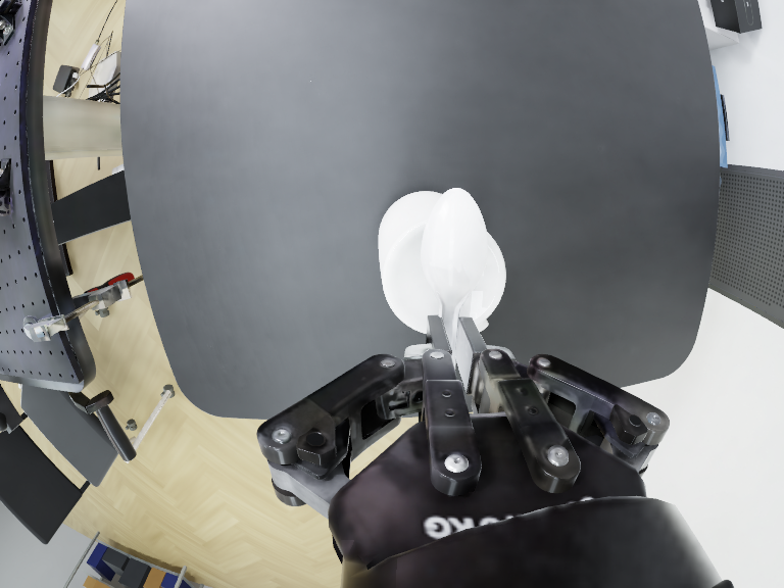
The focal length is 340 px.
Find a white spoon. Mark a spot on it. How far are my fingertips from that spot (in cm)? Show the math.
Where the fingertips would meet: at (446, 335), depth ≈ 17.1 cm
White spoon: at (461, 218), depth ≈ 14.2 cm
Forward = object depth − fingertip depth = 14.2 − 17.1 = -2.9 cm
Right of the fingertips ≈ 0.2 cm
Down from the fingertips ≈ -5.3 cm
Straight-line distance = √(forward² + right² + down²) = √((-2.9)² + 0.2² + (-5.3)²) = 6.0 cm
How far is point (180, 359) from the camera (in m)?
0.353
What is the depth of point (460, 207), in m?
0.143
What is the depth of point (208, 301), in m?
0.327
